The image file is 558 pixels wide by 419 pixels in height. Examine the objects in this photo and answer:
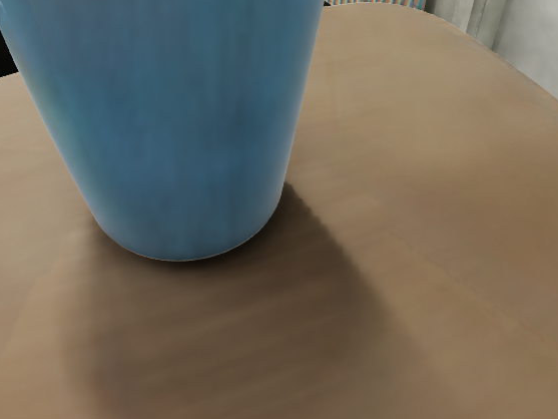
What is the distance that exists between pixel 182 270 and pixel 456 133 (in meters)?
0.11

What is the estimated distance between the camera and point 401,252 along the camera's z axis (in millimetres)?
124

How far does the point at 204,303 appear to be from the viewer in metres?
0.11

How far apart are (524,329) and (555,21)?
49.77 inches

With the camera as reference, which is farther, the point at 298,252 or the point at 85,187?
the point at 298,252

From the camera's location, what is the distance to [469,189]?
0.14m

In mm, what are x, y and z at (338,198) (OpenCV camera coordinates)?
(18, -3, 137)

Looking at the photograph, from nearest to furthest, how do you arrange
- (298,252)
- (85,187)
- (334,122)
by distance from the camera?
1. (85,187)
2. (298,252)
3. (334,122)

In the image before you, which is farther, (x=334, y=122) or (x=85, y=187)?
(x=334, y=122)

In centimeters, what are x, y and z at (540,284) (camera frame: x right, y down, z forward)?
(7.6, 2.3, 11.7)

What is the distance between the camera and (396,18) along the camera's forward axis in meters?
0.23

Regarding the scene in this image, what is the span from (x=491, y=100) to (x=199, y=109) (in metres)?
0.15

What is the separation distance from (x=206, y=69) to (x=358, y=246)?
0.238 ft

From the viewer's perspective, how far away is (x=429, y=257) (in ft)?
0.41

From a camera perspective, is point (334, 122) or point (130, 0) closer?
point (130, 0)

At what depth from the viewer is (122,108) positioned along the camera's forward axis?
72mm

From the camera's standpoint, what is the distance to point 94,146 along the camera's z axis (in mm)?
81

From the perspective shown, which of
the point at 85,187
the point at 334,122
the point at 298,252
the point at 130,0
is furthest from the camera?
the point at 334,122

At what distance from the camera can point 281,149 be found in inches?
4.06

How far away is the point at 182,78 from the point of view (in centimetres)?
6.9

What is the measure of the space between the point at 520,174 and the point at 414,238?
0.06 meters

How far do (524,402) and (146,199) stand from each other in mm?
100

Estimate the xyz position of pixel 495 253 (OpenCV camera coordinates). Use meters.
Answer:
(0.064, 0.014, 0.125)
